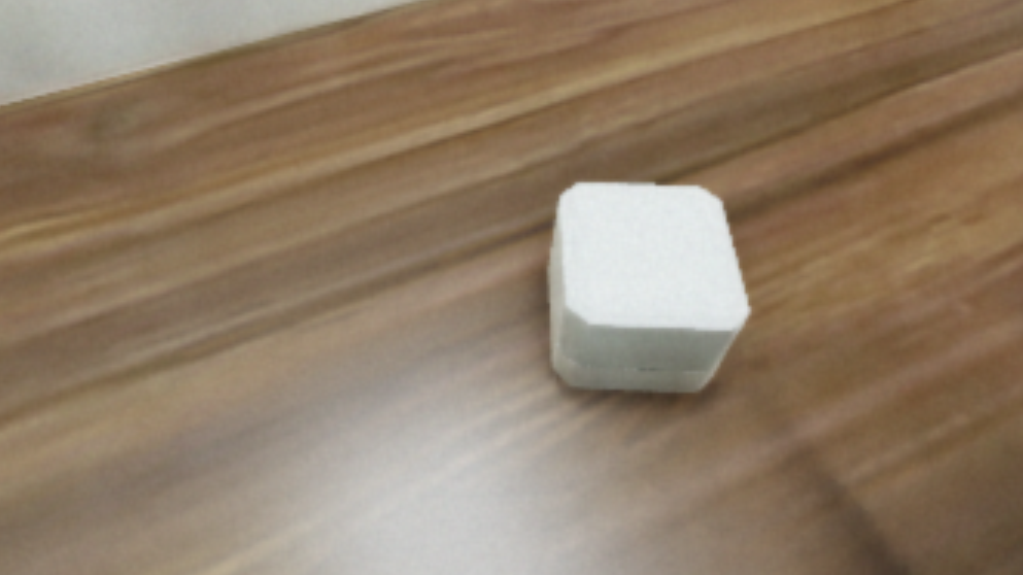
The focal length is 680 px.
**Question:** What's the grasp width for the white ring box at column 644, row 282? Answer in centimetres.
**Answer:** roughly 5.4 cm

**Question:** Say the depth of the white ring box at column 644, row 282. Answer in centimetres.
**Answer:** roughly 18.4 cm

